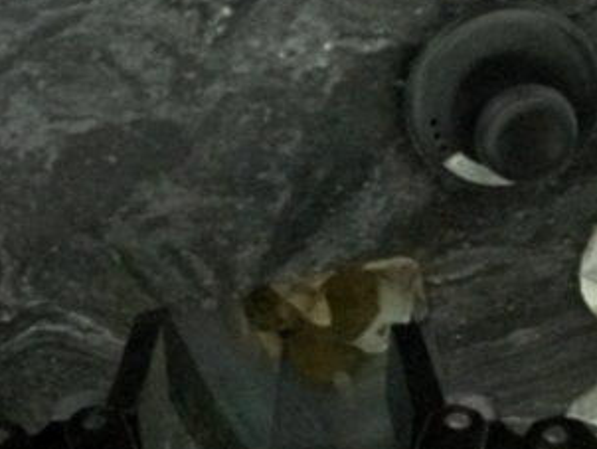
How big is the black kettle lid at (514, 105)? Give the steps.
True size ≈ 6.8 cm
Opposite edges: (437, 28), (570, 162)
Size in the image = √((570 − 437)² + (162 − 28)²) = 189 px
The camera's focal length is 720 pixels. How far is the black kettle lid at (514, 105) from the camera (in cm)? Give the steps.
Depth = focal length × true size / size in the image = 720 × 6.8 / 189 = 25.9 cm
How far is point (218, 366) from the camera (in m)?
0.558
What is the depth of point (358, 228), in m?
0.318
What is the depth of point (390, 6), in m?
0.261
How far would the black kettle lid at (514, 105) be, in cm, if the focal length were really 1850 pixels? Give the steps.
Depth = focal length × true size / size in the image = 1850 × 6.8 / 189 = 66.6 cm
